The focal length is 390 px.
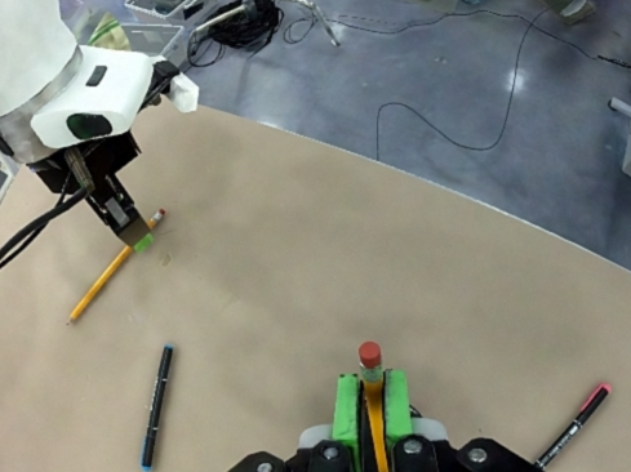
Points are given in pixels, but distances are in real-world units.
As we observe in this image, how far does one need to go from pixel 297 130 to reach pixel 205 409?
4.326ft

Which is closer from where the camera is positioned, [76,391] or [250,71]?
[76,391]

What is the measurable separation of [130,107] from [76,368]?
318 mm

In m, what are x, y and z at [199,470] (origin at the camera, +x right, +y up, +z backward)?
(-0.118, -0.221, -0.322)

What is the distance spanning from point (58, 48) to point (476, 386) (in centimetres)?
41.3

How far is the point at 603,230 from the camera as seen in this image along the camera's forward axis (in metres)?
1.18

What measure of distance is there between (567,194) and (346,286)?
1280 mm

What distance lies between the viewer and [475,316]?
330 mm

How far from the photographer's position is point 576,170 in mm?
1272

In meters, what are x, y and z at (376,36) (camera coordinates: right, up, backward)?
(0.259, 0.929, -1.656)

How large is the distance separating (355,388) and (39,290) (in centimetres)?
47.9

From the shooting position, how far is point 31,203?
19.01 inches

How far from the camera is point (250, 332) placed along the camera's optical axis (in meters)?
0.36

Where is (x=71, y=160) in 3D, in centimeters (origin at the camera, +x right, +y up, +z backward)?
(-17.2, 5.5, -23.9)

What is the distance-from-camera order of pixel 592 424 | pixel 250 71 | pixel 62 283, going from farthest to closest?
pixel 250 71 > pixel 62 283 > pixel 592 424

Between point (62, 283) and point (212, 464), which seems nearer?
point (212, 464)

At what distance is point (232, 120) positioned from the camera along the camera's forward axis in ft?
1.49

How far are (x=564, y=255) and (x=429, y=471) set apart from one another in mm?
329

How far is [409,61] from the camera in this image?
61.87 inches

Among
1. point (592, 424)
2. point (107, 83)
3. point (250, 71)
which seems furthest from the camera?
point (250, 71)

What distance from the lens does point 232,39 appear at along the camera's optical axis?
1.74m

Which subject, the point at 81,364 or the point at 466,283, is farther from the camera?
the point at 81,364

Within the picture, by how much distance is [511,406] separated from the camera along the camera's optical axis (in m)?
0.29
